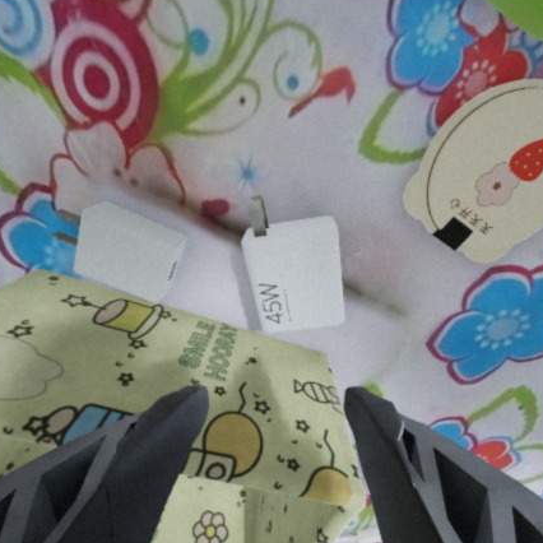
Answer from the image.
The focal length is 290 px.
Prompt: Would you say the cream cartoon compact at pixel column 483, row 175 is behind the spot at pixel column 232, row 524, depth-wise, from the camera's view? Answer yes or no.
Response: No

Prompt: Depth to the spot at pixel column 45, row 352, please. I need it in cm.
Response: 13.3 centimeters

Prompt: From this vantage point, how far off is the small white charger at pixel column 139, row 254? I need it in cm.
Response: 15.3 centimeters

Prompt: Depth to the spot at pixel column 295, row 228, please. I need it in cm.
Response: 14.7 centimeters

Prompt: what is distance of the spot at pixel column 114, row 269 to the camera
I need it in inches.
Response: 6.2 inches

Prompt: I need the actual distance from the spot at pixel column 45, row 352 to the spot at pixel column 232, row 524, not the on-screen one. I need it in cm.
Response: 19.0 centimeters

